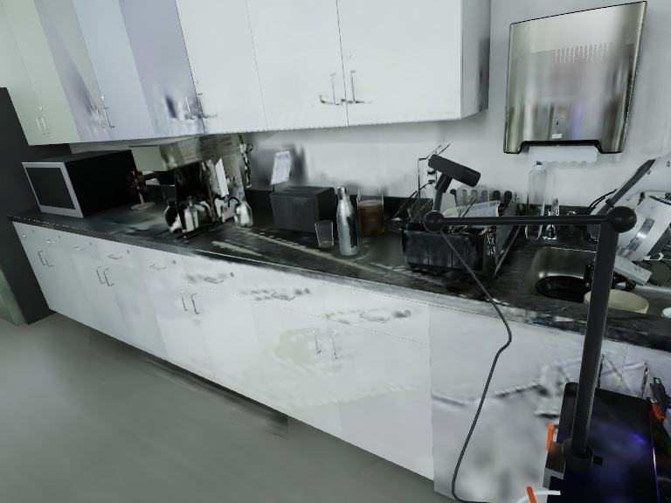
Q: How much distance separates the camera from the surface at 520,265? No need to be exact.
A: 1.3 m
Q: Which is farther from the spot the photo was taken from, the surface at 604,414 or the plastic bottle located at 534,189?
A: The plastic bottle located at 534,189
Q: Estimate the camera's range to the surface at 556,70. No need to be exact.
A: 1.2 m
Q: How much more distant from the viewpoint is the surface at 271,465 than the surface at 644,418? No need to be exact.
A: 0.9 m
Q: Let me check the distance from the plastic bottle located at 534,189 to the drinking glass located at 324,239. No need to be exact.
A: 0.8 m
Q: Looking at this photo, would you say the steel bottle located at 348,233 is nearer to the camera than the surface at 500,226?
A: No
